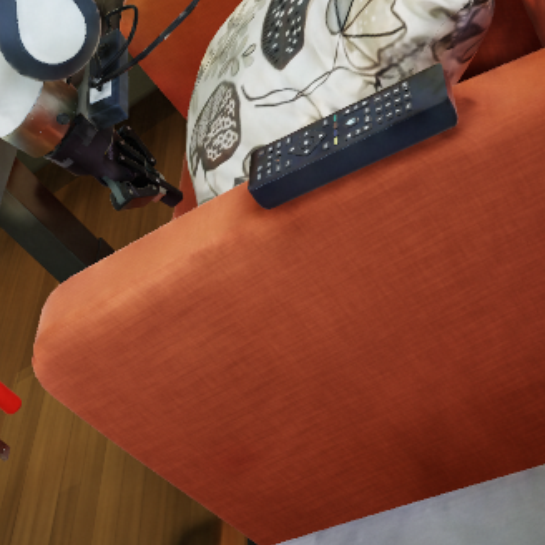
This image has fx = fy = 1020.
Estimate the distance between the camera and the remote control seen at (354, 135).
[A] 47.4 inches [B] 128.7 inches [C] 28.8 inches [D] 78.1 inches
[C]
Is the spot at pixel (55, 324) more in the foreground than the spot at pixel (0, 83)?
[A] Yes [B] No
[A]
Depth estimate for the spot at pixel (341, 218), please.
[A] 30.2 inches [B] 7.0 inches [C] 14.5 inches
[A]
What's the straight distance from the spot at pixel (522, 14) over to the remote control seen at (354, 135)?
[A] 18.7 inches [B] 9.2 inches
[A]
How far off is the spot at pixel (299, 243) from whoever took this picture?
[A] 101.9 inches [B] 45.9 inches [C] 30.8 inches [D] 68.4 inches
[C]
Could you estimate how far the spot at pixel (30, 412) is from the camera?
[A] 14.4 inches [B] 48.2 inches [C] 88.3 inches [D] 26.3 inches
[C]
